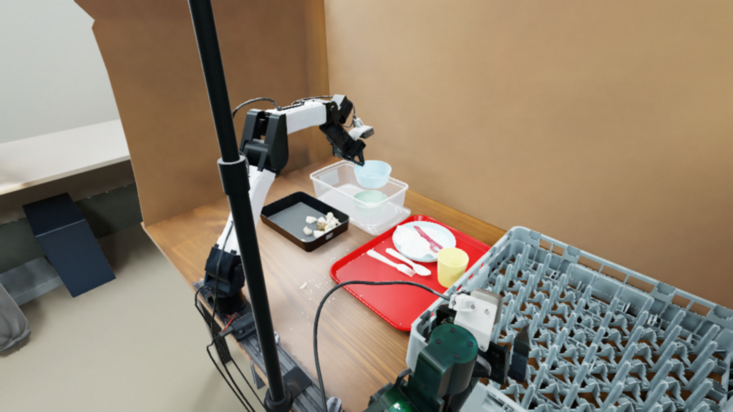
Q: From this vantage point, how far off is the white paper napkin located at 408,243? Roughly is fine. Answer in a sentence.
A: The camera's distance to the white paper napkin located at 408,243 comes out to 101 centimetres.
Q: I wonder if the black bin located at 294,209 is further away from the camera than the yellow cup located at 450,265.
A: yes
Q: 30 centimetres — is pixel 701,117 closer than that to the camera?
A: no
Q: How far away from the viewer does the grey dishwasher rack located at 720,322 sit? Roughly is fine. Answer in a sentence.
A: The range from the camera to the grey dishwasher rack located at 720,322 is 72 centimetres.
